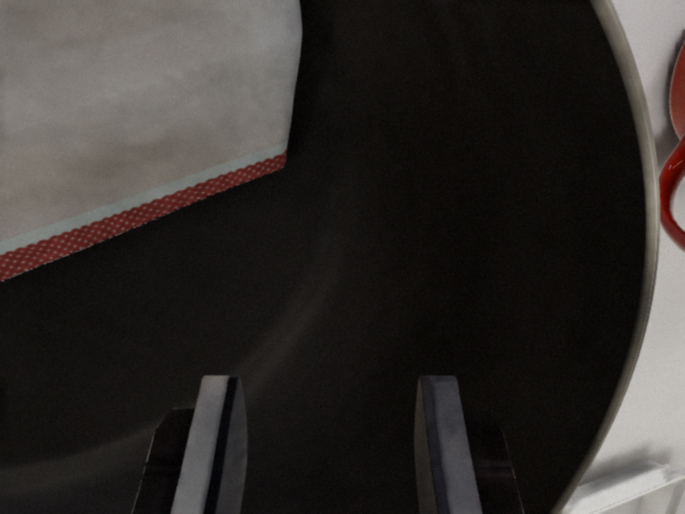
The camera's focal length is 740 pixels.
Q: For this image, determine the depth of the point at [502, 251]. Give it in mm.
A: It's 183 millimeters away.
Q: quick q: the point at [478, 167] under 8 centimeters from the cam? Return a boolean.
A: false
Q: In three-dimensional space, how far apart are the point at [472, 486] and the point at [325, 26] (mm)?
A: Estimated: 128 millimeters.
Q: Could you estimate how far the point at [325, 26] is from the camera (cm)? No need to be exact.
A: Maybe 19 centimeters.
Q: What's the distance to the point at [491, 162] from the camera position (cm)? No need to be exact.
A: Maybe 18 centimeters.
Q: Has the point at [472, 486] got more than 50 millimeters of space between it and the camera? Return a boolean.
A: true
